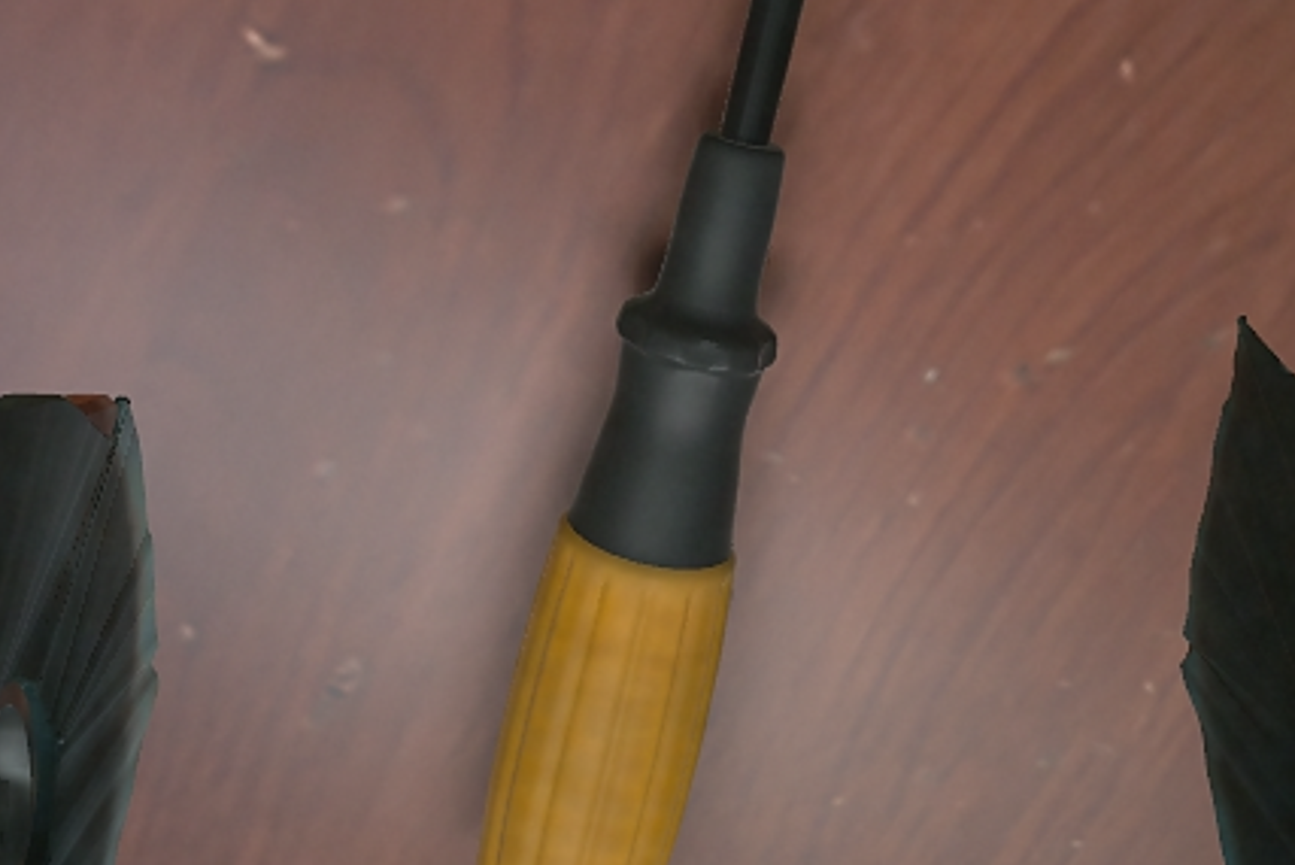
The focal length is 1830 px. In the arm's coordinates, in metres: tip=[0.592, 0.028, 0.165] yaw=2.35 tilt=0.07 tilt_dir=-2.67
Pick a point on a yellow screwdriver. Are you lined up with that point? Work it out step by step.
Yellow screwdriver: pixel (696, 332)
Going straight down, the gripper lands at: (620, 24)
Offset right in the picture ≈ 0.007 m
Offset up in the picture ≈ -0.027 m
Picture right, in the arm's axes = (cos(yaw), sin(yaw)) = (cos(2.35), sin(2.35)) = (-0.703, 0.711)
Picture up, in the arm's axes = (-sin(yaw), cos(yaw)) = (-0.711, -0.703)
Move = offset right · picture right + offset up · picture up = 0.007 · (-0.703, 0.711) + (-0.027) · (-0.711, -0.703) = (0.014, 0.024) m
New position = tip + move = (0.592, 0.028) + (0.014, 0.024) = (0.606, 0.052) m
Distance to move = √(0.014² + 0.024²) = 0.028 m
Lined up (within 0.02 m)? 0.028 ≥ 0.02, so no
